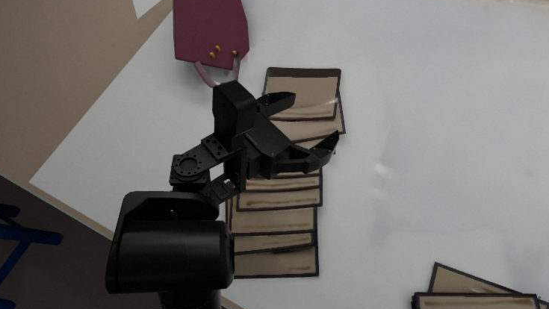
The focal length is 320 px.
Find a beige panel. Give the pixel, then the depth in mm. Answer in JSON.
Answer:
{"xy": [258, 243], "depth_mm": 645}

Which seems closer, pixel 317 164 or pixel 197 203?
pixel 197 203

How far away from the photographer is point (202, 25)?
0.791 metres

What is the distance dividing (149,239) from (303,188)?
387 millimetres

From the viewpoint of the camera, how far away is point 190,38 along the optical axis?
30.53 inches

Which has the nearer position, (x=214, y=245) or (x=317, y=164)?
(x=214, y=245)

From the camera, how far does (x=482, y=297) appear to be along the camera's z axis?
52.5 centimetres

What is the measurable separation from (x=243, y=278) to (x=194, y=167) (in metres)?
0.339

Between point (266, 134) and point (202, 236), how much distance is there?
167 mm

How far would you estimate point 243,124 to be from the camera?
35.7 cm

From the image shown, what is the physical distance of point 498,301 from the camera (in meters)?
0.517

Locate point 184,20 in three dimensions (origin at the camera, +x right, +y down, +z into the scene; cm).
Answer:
(-21.9, -32.8, 78.8)

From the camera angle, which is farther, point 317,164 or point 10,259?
point 10,259

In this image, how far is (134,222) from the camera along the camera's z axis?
355mm

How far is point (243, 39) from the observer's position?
0.838 meters

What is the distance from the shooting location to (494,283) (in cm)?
55.4

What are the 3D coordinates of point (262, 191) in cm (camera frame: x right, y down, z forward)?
(-2.6, 7.9, 68.9)

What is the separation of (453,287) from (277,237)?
0.327m
